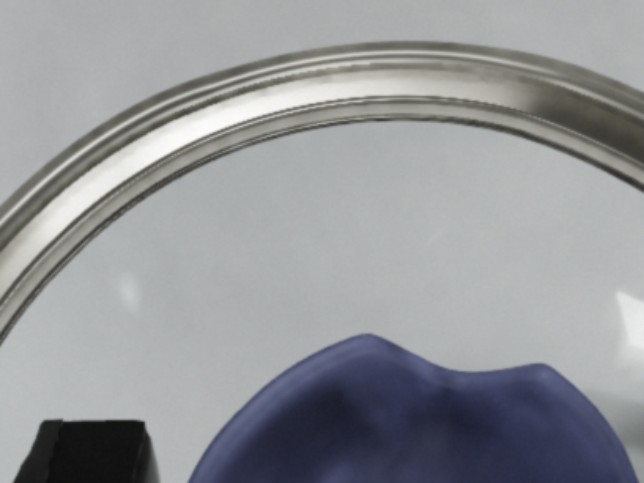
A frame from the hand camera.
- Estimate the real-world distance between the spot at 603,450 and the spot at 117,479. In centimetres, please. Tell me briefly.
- That's roughly 5.5 centimeters.
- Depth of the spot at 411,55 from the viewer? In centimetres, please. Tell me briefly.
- 21.1 centimeters.
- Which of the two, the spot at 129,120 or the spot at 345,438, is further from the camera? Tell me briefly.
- The spot at 129,120 lies farther out.
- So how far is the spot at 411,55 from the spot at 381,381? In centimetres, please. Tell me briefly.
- ~6.9 centimeters
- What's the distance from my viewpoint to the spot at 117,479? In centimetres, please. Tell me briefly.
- I'd estimate 15.4 centimeters.
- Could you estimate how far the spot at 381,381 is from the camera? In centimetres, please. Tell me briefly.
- Roughly 15.9 centimeters from the viewpoint.
